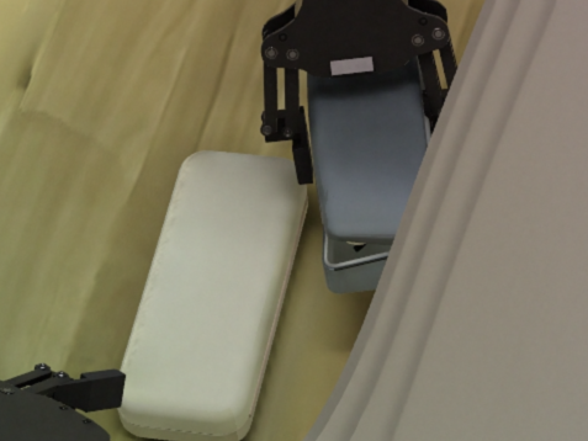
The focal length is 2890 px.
[request] camera to the cream glasses case at (199, 256) distance pls
1. 0.71 metres
2. 1.44 metres
[reply] 2. 1.44 metres
[request] How far does the camera sit from the point at (149, 64)?
1. 0.84 metres
2. 1.57 metres
[reply] 2. 1.57 metres
[request] How much distance separates the camera from the point at (545, 338)?
1. 1.34 metres
2. 0.63 metres
[reply] 2. 0.63 metres
[request] Which is closer: the point at (56, 217), the point at (492, 160)?
1. the point at (56, 217)
2. the point at (492, 160)
[reply] 2. the point at (492, 160)
[request] farther from camera: the point at (365, 16) or the point at (528, 270)?
1. the point at (365, 16)
2. the point at (528, 270)
[reply] 1. the point at (365, 16)
